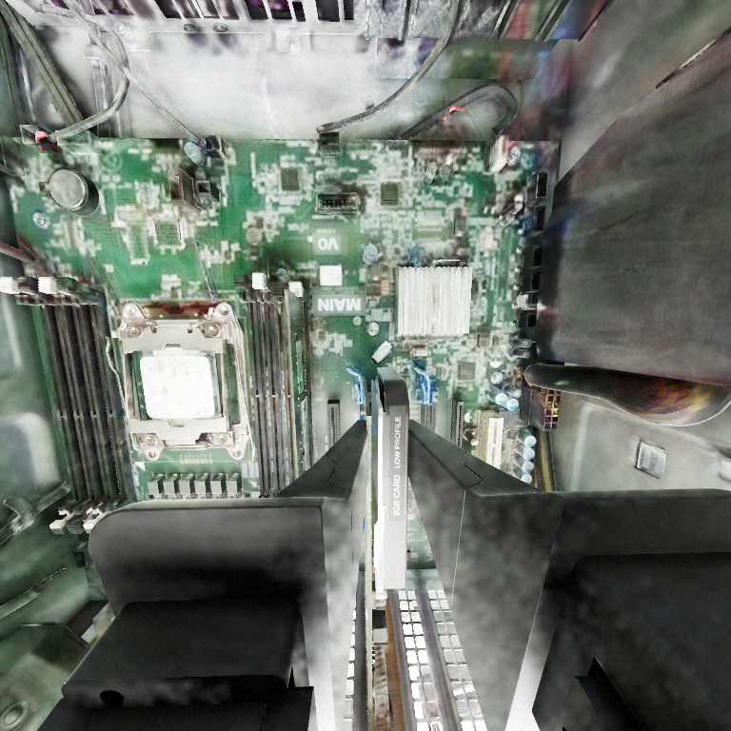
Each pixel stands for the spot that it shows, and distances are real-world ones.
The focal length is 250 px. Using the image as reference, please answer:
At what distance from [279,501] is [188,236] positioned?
0.581 feet

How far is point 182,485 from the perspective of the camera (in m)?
0.162

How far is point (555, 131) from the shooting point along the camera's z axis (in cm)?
15.0

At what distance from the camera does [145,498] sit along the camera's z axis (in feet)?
0.558

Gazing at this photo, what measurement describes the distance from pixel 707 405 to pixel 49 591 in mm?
349

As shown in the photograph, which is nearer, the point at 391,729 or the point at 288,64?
the point at 391,729

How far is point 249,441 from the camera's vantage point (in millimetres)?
166

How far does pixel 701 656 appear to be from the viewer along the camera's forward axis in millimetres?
23

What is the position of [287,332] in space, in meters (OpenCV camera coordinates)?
(-0.039, -0.016, 0.122)

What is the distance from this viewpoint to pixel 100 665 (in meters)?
0.027

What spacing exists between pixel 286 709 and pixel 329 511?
2.0cm

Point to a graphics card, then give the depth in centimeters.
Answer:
(393, 444), 9.0 centimeters

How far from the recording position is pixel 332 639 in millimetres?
38

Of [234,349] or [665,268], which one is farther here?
[234,349]

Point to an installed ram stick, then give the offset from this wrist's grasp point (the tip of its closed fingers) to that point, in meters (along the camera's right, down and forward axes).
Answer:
(295, 365), offset (-0.044, -0.028, 0.027)

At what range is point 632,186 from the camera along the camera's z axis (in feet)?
0.284

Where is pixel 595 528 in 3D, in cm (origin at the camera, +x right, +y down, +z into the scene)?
(2.9, 2.1, 3.1)

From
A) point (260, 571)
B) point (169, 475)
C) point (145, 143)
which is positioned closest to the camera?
point (260, 571)

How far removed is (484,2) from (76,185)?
21.5 centimetres
